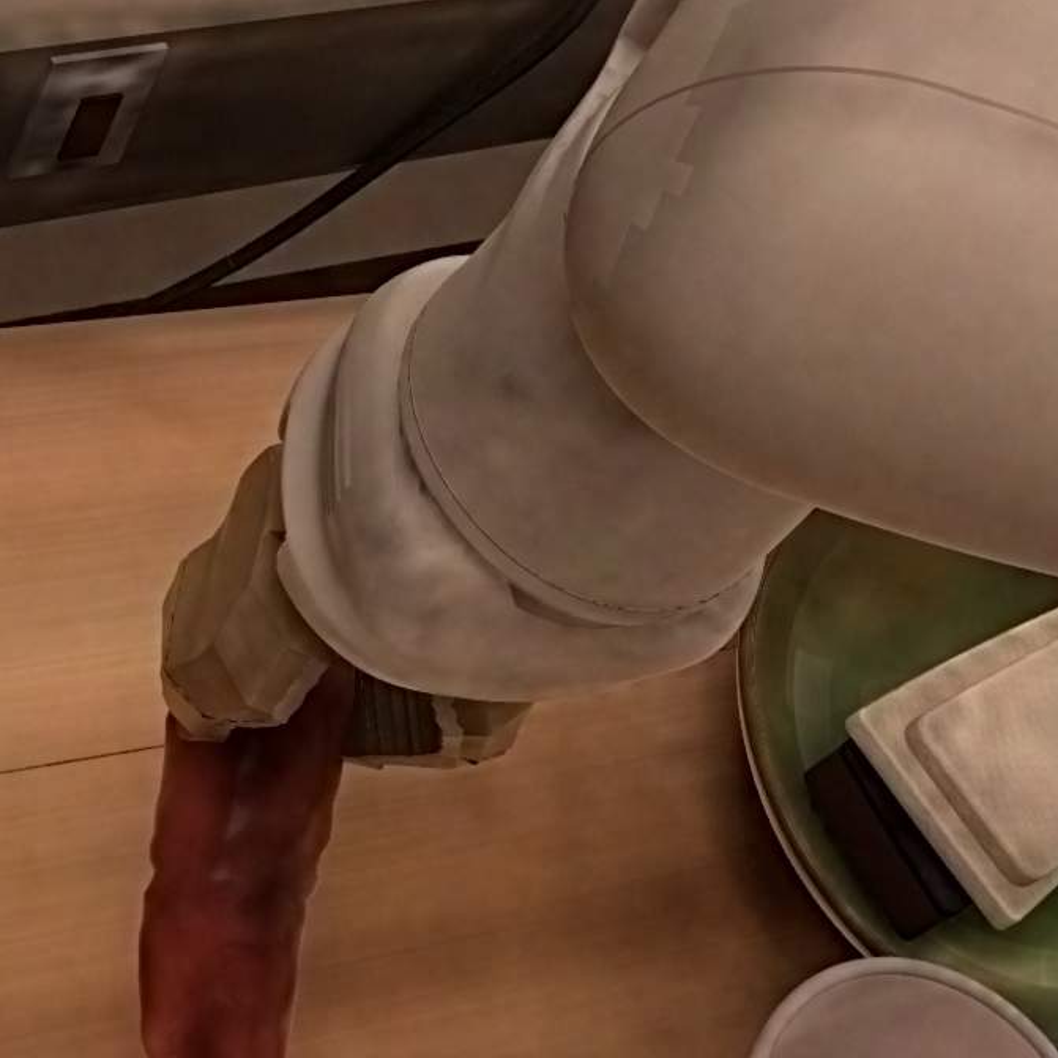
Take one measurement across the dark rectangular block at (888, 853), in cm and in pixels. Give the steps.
Actual size ≈ 5.9 cm
Edges: (819, 761), (940, 923)
Apparent size = √((940 - 819)² + (923 - 761)²) = 202 px
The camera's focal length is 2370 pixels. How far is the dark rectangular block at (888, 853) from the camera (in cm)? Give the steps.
Distance = focal length × actual size / apparent size = 2370 × 5.9 / 202 = 69.2 cm
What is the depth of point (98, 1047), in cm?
65.9
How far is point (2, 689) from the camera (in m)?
0.702
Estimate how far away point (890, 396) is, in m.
0.314
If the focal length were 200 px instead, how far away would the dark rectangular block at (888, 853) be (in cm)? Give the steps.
Distance = focal length × actual size / apparent size = 200 × 5.9 / 202 = 5.8 cm
